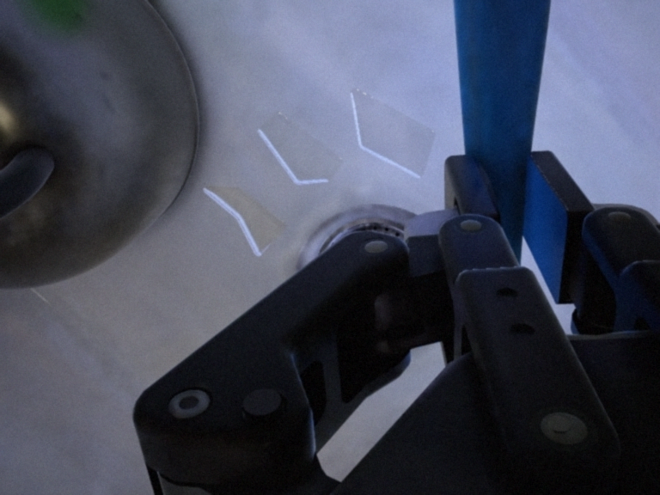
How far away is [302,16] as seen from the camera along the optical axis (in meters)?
0.38

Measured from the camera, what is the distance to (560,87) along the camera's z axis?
37.6 centimetres

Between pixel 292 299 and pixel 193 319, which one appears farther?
pixel 193 319

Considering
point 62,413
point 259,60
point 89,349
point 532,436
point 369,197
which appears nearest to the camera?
point 532,436

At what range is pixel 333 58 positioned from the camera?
39.1 cm

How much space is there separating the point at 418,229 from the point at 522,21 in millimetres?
53

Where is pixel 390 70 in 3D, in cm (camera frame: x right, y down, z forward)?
(3.6, -10.4, 38.9)

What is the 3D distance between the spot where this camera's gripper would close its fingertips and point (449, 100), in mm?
236

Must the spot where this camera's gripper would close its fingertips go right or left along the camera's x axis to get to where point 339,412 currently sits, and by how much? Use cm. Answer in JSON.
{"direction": "left", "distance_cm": 4.1}

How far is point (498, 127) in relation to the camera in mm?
155

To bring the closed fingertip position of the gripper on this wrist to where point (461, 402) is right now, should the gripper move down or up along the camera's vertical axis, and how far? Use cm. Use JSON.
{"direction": "down", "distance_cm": 3.5}

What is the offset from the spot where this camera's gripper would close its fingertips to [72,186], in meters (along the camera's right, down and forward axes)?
(-0.168, -0.015, 0.156)

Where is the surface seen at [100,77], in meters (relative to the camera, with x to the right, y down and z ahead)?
(-0.113, -0.084, 0.326)

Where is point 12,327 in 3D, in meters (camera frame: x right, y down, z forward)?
(-0.232, 0.059, 0.482)

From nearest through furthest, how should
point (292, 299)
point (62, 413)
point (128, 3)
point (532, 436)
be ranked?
1. point (532, 436)
2. point (292, 299)
3. point (128, 3)
4. point (62, 413)

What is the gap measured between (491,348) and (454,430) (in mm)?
11

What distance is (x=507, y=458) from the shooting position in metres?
0.07

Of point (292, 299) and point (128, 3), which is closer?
point (292, 299)

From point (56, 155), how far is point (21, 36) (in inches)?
2.21

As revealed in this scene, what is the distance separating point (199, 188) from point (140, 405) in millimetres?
368

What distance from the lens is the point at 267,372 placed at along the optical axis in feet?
0.30

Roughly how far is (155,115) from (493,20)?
0.823 ft

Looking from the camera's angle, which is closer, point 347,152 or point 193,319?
point 347,152

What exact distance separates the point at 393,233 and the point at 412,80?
113 mm

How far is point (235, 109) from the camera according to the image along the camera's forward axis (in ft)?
1.36

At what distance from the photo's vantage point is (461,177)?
14.9 cm

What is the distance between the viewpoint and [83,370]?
0.50 m
